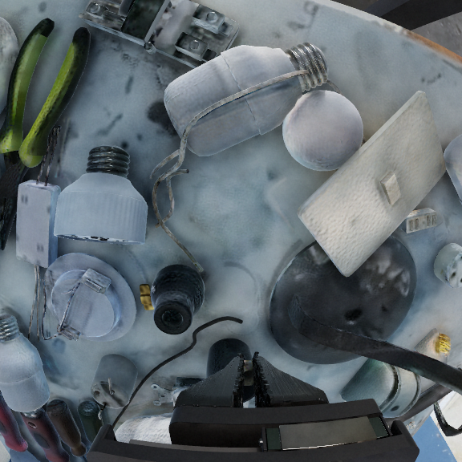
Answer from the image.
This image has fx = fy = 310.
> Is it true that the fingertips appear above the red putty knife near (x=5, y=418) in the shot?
Yes.
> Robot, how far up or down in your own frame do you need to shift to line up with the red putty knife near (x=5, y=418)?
Should be 152 mm down.
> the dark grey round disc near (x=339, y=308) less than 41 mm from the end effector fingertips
No
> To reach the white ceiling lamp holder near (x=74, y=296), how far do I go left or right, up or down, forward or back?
Move the gripper 125 mm left, 26 mm up and 31 mm forward.
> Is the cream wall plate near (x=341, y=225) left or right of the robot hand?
The cream wall plate near (x=341, y=225)? right.
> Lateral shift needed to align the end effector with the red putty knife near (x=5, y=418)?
Something like 284 mm left.
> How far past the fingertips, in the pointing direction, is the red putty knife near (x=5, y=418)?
Around 44 mm to go.
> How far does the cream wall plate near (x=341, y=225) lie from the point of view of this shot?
170 mm or so.
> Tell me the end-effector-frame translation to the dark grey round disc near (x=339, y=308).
Using the gripper's own axes, the move from the fingertips to the dark grey round disc near (x=339, y=308) is 69 mm right, 12 mm up and 51 mm forward.
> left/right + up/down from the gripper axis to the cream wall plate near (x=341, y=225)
In the tool frame, pointing the fingers straight at the cream wall plate near (x=341, y=225) calls for a shift of 52 mm right and 80 mm up.
